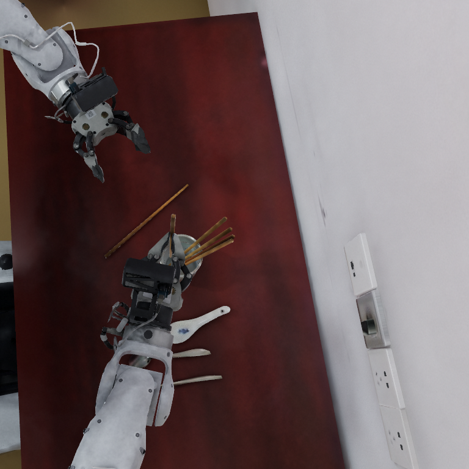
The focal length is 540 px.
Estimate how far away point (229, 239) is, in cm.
95.5
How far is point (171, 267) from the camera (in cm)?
72.5
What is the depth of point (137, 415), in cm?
70.3
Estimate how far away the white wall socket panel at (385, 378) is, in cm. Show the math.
Actual span ≈ 8.4 cm
Edges: (378, 348), (392, 407)
Span in the image = sqrt((392 - 378)^2 + (407 - 348)^2) = 61 px
Depth = focal length * actual span / span in the image = 540 * 8.4 / 61 = 74.4 cm
